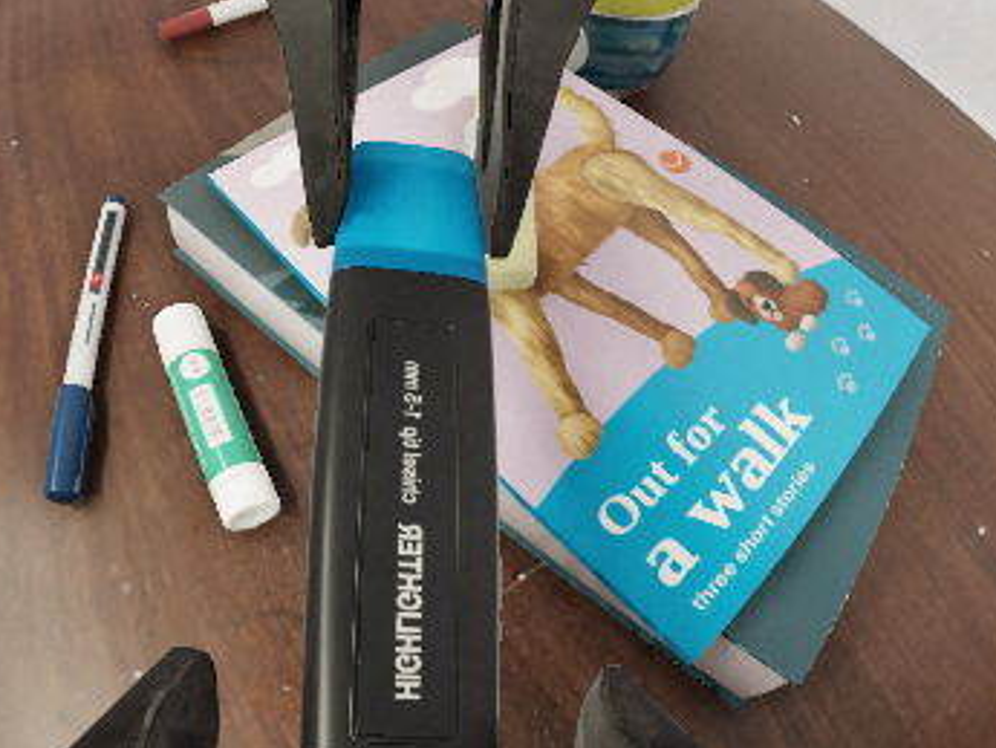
Distance from the claw tips to the black highlighter at (x=379, y=480) is estimated at 1.2in.
Right now, the white marker at (x=93, y=319) is 8.3in from the gripper tips.
